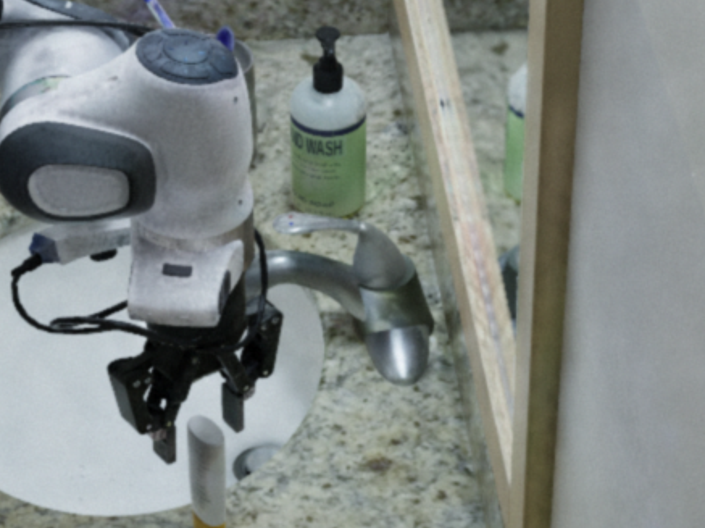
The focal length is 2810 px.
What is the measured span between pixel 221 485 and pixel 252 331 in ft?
0.62

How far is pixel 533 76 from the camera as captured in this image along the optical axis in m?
1.79

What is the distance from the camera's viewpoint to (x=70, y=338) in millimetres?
2560

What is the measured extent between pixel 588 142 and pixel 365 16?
1.03m

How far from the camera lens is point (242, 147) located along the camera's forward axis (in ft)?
6.40

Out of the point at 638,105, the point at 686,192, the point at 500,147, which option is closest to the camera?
the point at 686,192

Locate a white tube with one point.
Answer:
(199, 438)

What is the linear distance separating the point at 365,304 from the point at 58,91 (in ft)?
1.66

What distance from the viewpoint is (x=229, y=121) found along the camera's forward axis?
192.7 centimetres

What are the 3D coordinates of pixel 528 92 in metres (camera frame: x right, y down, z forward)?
(0.114, -0.111, 1.818)

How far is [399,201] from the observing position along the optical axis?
254.7 centimetres

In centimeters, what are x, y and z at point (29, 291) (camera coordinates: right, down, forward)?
(-29.3, 2.5, 255.7)

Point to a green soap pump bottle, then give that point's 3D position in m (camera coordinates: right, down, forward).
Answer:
[336,183], at (-0.014, -0.071, 2.492)

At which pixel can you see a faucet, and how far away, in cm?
[375, 255], 234.6 cm

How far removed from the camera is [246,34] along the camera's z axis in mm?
2741

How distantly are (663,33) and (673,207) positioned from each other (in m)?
0.09

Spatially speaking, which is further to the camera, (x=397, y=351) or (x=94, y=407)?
(x=94, y=407)

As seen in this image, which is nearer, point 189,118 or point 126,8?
point 189,118

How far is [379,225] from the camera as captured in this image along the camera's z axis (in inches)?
99.20

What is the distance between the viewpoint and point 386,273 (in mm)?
2352
